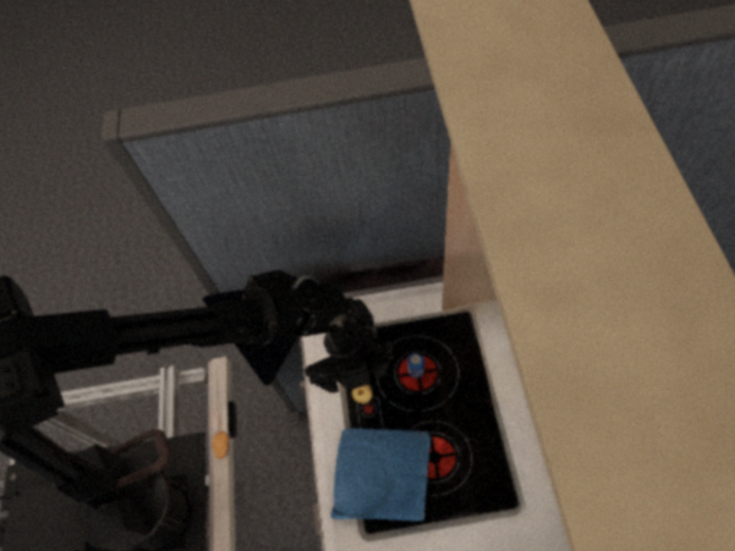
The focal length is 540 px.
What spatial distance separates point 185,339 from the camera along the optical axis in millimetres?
418

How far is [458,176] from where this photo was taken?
536mm

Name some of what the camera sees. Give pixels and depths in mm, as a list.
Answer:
- blue cloth [364, 472]: 634 mm

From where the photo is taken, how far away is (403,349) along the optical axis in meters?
0.72

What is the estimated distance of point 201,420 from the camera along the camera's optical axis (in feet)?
4.49

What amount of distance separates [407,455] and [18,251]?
1.60m

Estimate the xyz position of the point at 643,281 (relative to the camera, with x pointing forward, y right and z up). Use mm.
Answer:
(264, 135, -6)

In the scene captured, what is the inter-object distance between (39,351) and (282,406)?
42.05 inches

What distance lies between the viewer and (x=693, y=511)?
20.4 cm

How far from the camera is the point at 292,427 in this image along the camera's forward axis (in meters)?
1.33

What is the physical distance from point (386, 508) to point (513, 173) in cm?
44.7

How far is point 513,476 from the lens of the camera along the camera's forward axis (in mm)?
617

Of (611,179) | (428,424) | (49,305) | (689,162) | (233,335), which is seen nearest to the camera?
(611,179)

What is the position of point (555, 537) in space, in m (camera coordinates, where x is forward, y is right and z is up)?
(0.579, 0.214, -0.302)

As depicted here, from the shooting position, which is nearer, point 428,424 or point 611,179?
point 611,179

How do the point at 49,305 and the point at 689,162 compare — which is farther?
the point at 49,305

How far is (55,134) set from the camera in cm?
201.1

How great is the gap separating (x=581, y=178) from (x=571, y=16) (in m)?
0.14
